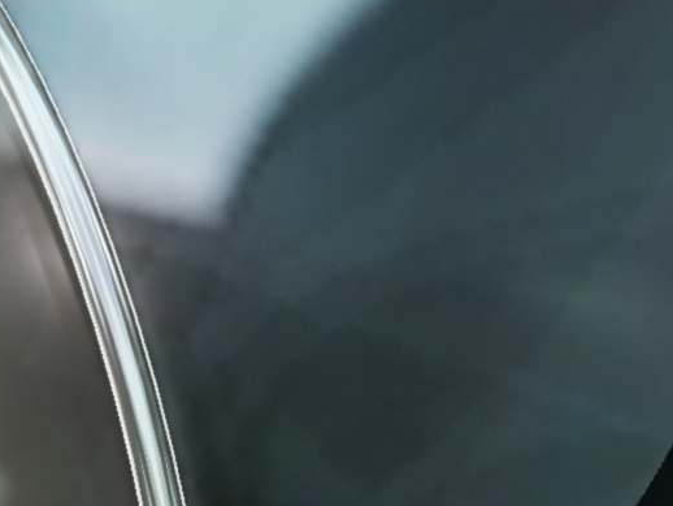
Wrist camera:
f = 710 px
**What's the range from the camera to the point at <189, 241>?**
roughly 8.1 cm

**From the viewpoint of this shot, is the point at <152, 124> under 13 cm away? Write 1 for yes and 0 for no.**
1

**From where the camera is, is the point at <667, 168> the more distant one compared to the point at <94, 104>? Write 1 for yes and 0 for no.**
0

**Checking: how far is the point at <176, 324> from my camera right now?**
roughly 8.2 cm

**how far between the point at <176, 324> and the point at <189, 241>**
roughly 1.0 cm

